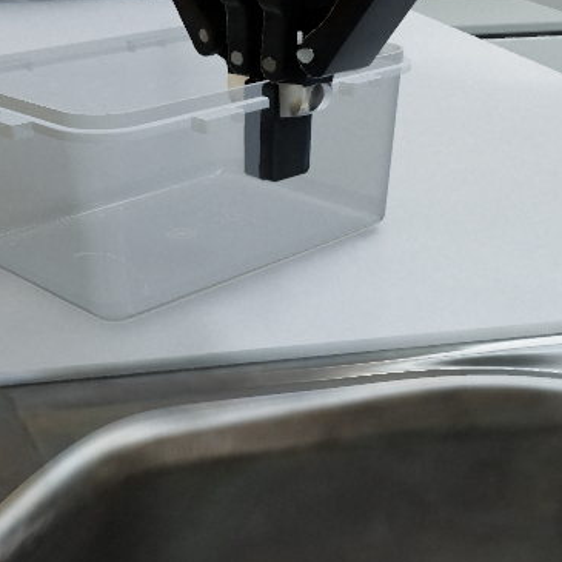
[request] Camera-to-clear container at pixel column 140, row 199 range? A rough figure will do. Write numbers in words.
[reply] Thirteen inches.
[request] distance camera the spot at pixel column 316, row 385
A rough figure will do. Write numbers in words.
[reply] Thirteen inches.
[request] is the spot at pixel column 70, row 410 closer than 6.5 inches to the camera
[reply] Nope.
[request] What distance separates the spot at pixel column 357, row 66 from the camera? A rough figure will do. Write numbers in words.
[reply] Fourteen inches.
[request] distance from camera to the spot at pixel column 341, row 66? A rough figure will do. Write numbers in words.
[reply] Fourteen inches.
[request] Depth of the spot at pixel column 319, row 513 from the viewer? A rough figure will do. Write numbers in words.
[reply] Thirteen inches.
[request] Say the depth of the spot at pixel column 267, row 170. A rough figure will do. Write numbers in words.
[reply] Fifteen inches.
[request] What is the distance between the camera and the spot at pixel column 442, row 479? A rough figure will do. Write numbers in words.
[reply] Fourteen inches.
